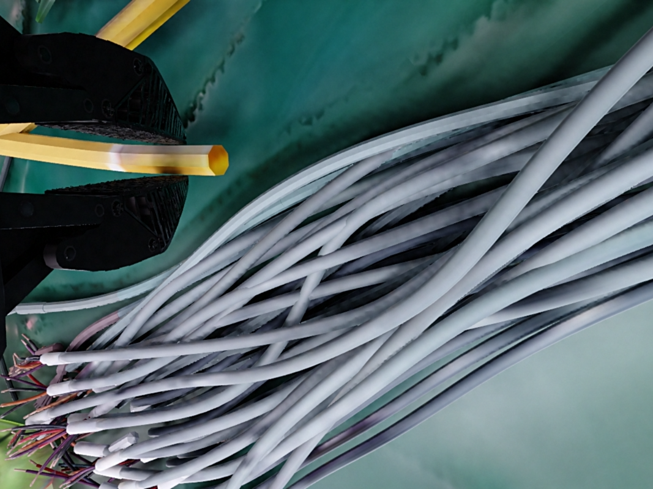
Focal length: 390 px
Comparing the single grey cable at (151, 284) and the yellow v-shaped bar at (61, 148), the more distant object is the single grey cable.
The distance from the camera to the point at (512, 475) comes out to 0.186 metres.
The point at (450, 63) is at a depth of 0.160 metres.
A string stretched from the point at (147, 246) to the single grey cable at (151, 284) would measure 0.097 metres.
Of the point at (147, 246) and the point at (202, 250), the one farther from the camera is the point at (202, 250).
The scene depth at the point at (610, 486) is 0.171 metres.
